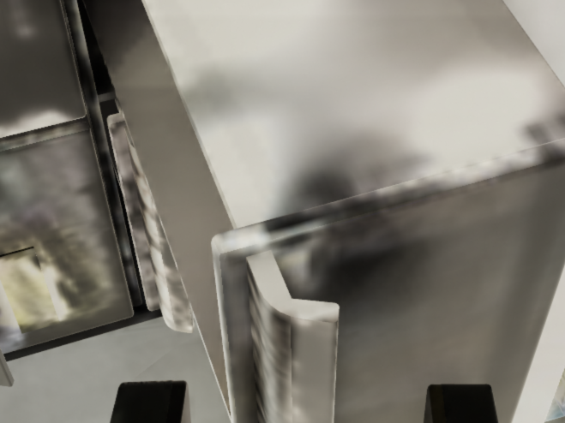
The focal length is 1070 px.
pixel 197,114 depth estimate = 4.5 inches
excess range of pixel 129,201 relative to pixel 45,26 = 1.7 inches
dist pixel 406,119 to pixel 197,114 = 0.9 inches
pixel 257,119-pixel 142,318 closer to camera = pixel 257,119
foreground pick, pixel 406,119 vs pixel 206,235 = pixel 406,119
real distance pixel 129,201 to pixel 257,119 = 4.7 inches
